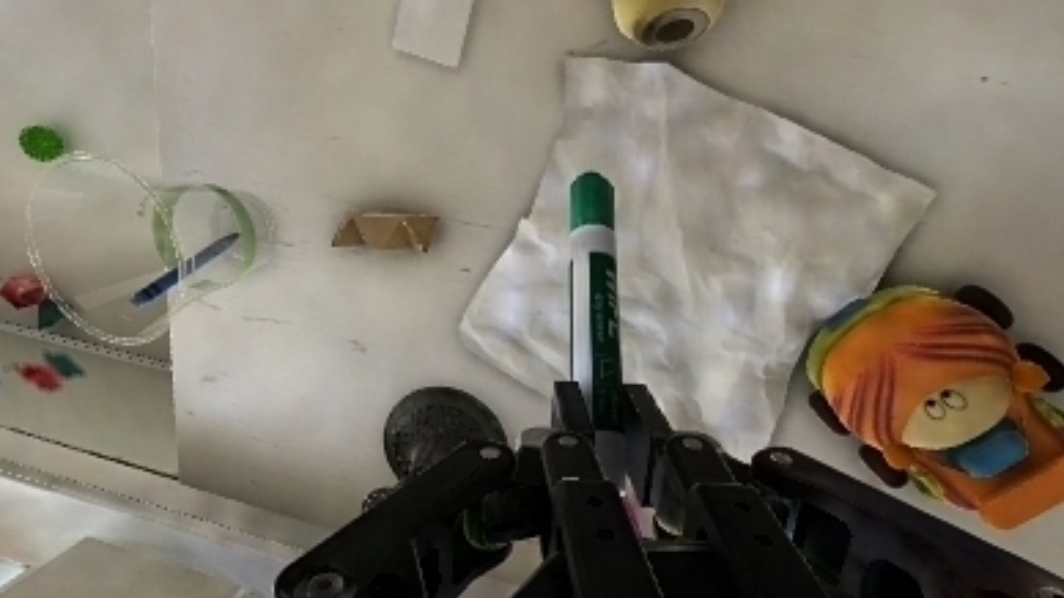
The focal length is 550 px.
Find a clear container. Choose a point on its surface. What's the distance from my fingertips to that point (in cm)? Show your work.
Where the fingertips would meet: pixel (600, 412), depth ≈ 17.4 cm
Clear container: pixel (78, 245), depth ≈ 30.2 cm
Forward = object depth − fingertip depth = 30.2 − 17.4 = 12.8 cm
Right of the fingertips ≈ -26.5 cm
Down from the fingertips ≈ -7.8 cm
Straight-line distance = √(forward² + right² + down²) = √(12.8² + (-26.5)² + (-7.8)²) = 30.4 cm
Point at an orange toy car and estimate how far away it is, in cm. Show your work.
Position in the image: (999, 459)
Edge pixels: (880, 481), (1018, 343)
Apparent size = √((1018 − 880)² + (481 − 343)²) = 195 px
True size ≈ 9.5 cm
Distance from the camera = focal length × true size / apparent size = 550 × 9.5 / 195 = 26.8 cm
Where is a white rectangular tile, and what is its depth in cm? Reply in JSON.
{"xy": [442, 23], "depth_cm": 30.3}
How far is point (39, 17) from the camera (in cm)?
58.7
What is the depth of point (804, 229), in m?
0.287
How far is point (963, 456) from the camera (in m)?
0.266
